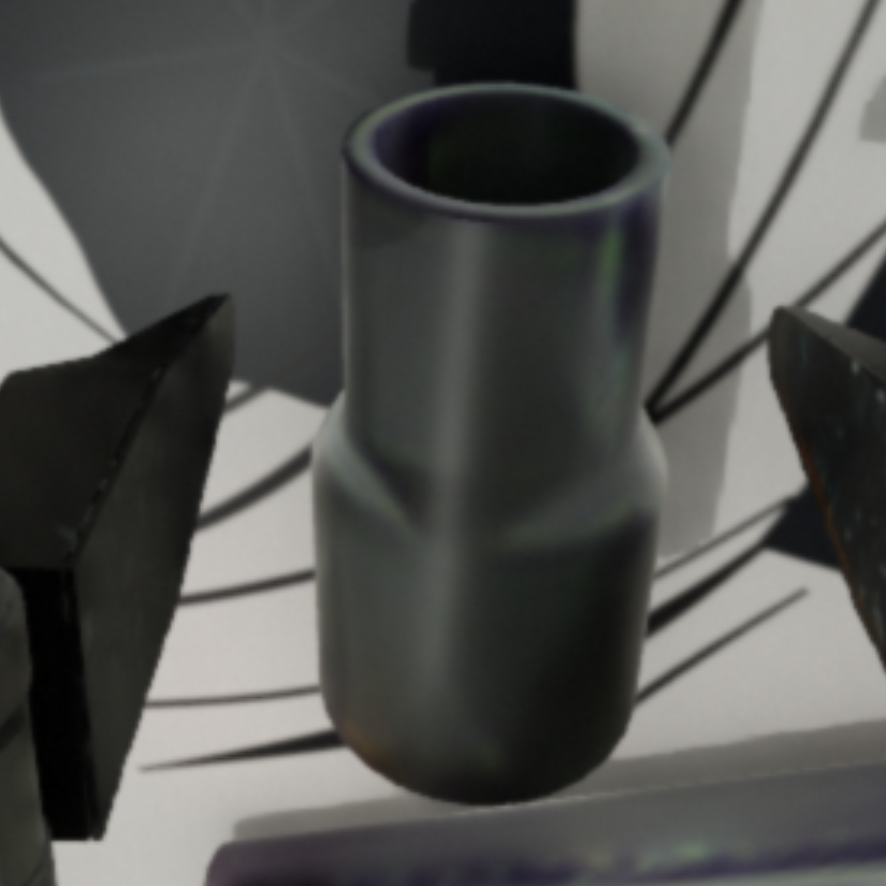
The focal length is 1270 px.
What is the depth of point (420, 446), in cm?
13.4
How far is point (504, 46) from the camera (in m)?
0.149
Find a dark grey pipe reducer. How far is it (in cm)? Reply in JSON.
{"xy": [552, 223], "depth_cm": 11.9}
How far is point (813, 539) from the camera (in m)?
0.177
